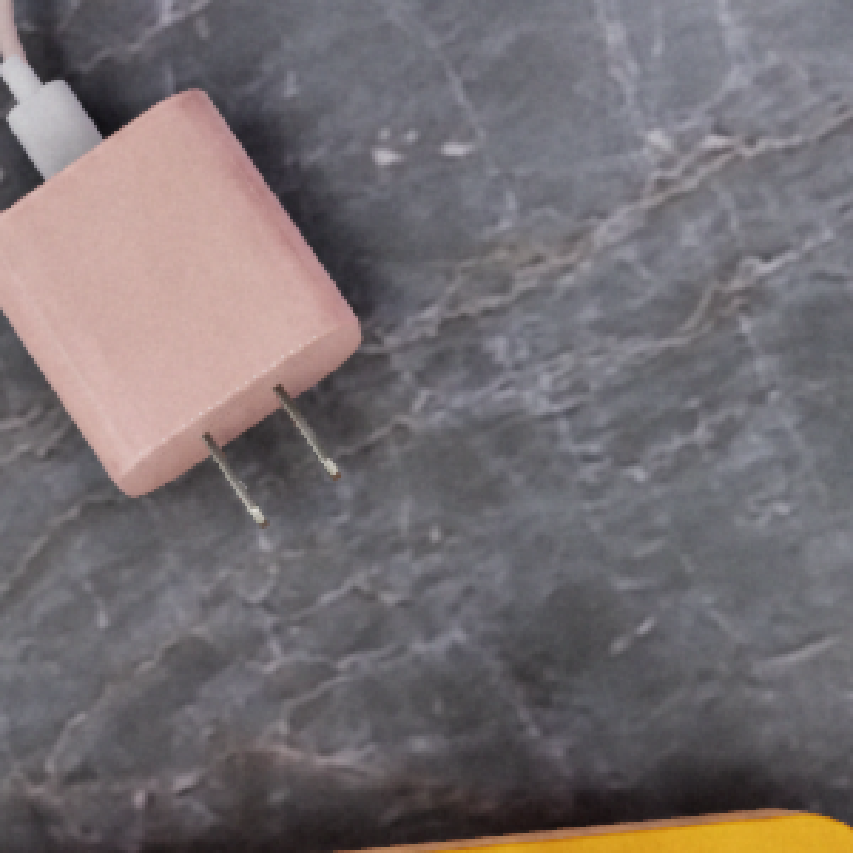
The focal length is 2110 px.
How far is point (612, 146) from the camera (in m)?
0.32
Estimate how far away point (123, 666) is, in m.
0.33
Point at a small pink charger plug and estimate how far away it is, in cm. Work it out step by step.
Position in the image: (86, 268)
Edge pixels: (8, 59), (252, 426)
Span in the image = √((252 − 8)² + (426 − 59)²) = 441 px
True span ≈ 6.6 cm
Depth = focal length × true span / span in the image = 2110 × 6.6 / 441 = 31.6 cm
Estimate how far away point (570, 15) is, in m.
0.32
